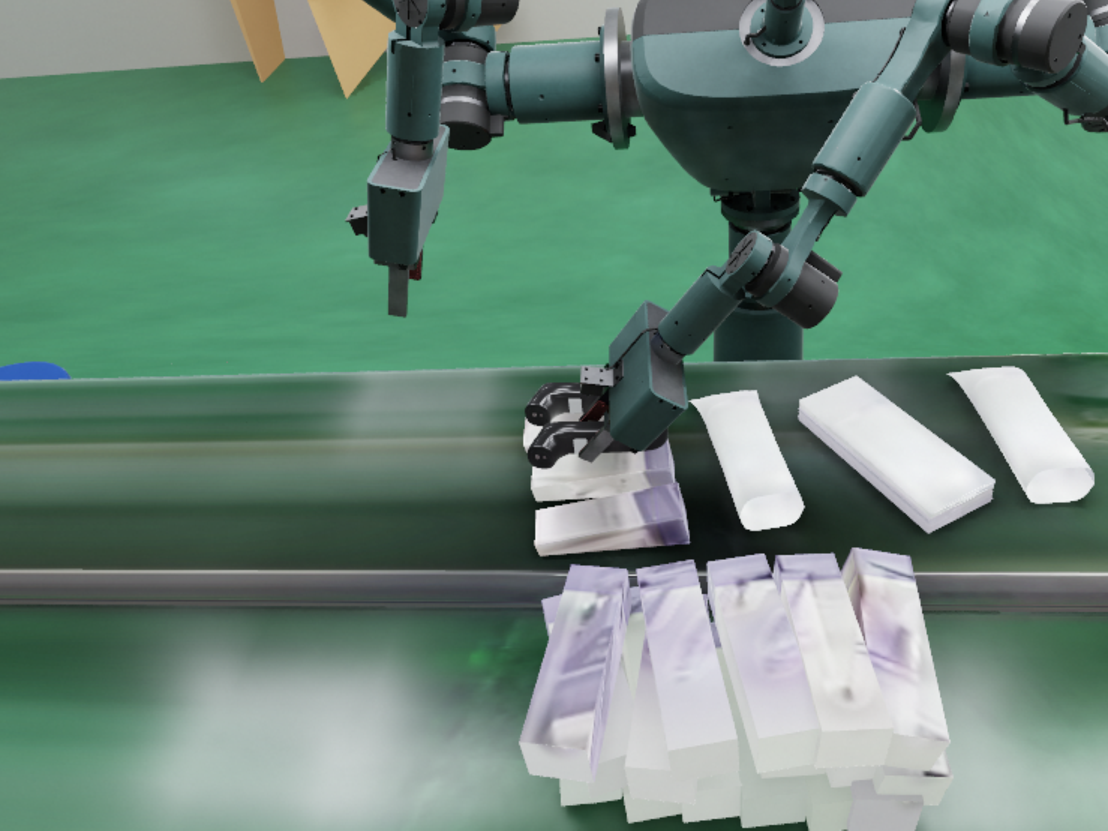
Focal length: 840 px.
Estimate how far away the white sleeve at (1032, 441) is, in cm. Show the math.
True size ≈ 18.1 cm
Opposite edges: (985, 369), (1071, 500)
Size in pixels = √((1071 − 985)² + (500 − 369)²) = 157 px
Distance from the camera = focal length × true size ÷ size in pixels = 840 × 18.1 ÷ 157 = 96.8 cm
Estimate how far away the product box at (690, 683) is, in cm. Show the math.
True size ≈ 16.3 cm
Opposite edges: (670, 564), (707, 776)
Size in pixels = √((707 − 670)² + (776 − 564)²) = 215 px
Distance from the camera = focal length × true size ÷ size in pixels = 840 × 16.3 ÷ 215 = 63.7 cm
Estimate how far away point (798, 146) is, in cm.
102.7
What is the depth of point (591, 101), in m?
1.009
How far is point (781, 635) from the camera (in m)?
0.640
